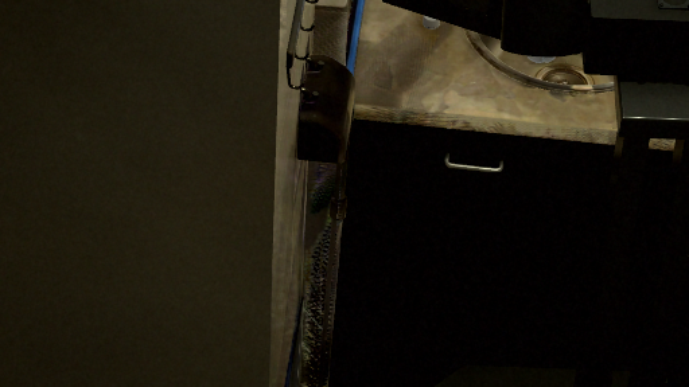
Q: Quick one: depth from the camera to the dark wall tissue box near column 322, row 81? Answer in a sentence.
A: The distance from the camera to the dark wall tissue box near column 322, row 81 comes out to 430 centimetres.
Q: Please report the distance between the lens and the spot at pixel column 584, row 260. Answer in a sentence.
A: From where the picture was taken, the spot at pixel column 584, row 260 is about 471 centimetres away.
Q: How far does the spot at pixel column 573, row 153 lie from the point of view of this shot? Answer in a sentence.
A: The range from the camera to the spot at pixel column 573, row 153 is 453 centimetres.
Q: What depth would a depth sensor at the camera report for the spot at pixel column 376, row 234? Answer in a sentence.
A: The scene depth at the spot at pixel column 376, row 234 is 473 centimetres.
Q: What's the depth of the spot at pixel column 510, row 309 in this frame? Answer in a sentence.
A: Relative to the camera, the spot at pixel column 510, row 309 sits at a depth of 483 centimetres.
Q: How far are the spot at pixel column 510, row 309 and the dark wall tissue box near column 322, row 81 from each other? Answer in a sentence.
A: The Euclidean distance from the spot at pixel column 510, row 309 to the dark wall tissue box near column 322, row 81 measures 75 centimetres.
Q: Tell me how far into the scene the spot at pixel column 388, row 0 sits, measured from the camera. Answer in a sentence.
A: In camera coordinates, the spot at pixel column 388, row 0 has a depth of 430 centimetres.
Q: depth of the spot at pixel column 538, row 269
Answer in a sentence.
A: The spot at pixel column 538, row 269 appears at a camera distance of 474 centimetres.
